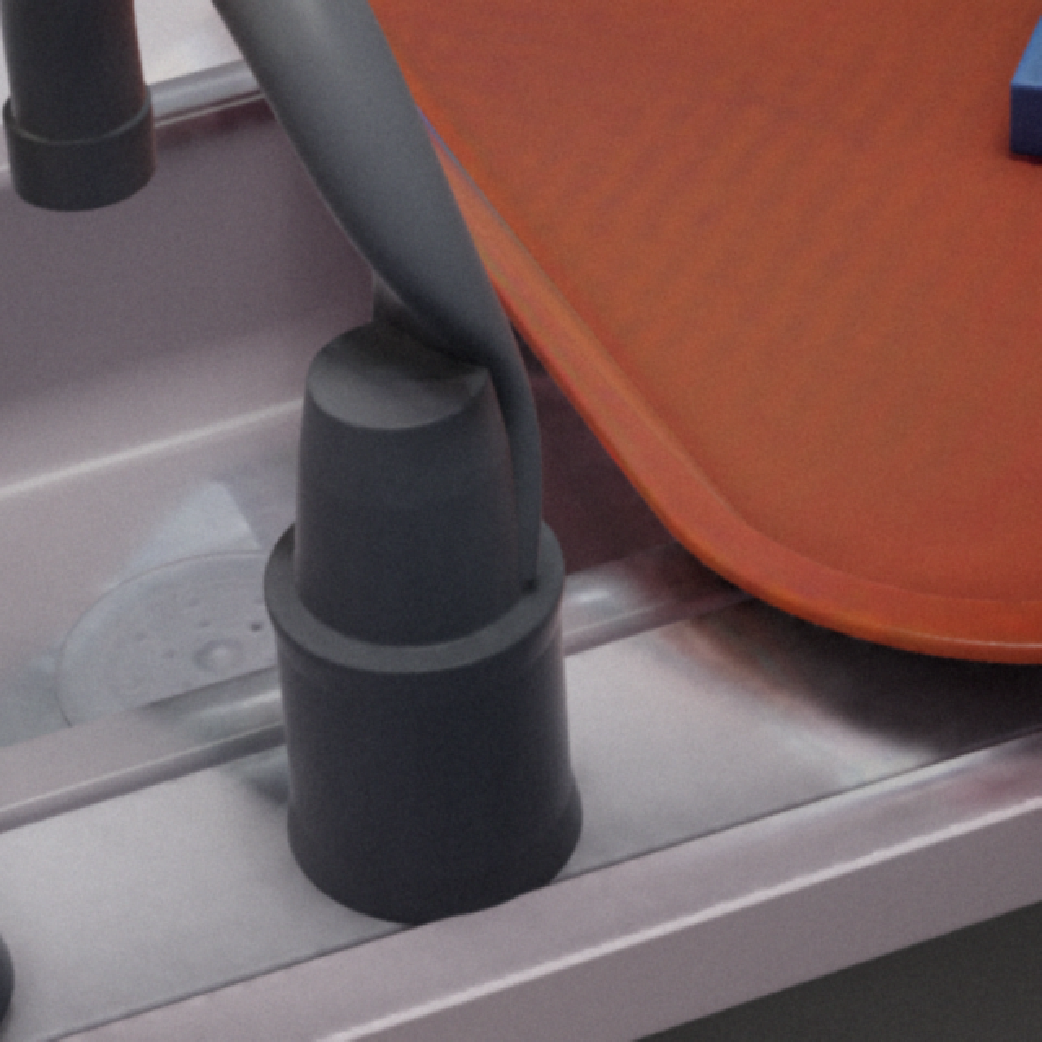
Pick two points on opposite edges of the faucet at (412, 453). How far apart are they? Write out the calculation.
Physical span ≈ 3.3 cm
Edge pixels: (297, 464), (540, 442)
Span in the image = √((540 - 297)² + (464 - 442)²) = 244 px
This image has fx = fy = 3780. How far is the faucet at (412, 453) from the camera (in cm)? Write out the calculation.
Distance from the camera = focal length × physical span / span in the image = 3780 × 3.3 / 244 = 51.1 cm
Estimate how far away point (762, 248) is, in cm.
64.6
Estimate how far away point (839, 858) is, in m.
0.537
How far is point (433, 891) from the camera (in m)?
0.534
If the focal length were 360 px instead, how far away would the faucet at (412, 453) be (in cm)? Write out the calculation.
Distance from the camera = focal length × physical span / span in the image = 360 × 3.3 / 244 = 4.9 cm
